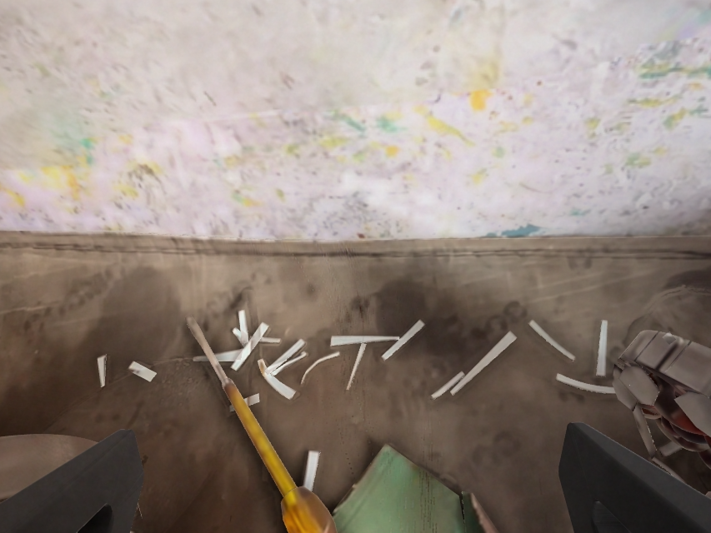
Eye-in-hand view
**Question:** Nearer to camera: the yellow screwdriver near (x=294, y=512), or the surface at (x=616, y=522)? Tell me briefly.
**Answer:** The surface at (x=616, y=522) is in front.

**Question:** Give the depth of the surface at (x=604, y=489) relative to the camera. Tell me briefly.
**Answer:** Approximately 0.093 meters.

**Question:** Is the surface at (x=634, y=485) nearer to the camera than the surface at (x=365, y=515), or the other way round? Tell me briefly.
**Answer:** Going with the surface at (x=634, y=485).

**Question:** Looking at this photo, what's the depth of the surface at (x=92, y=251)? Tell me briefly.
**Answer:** I'd say 0.284 meters.

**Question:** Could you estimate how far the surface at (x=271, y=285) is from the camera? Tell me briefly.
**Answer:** I'd say 0.288 meters.

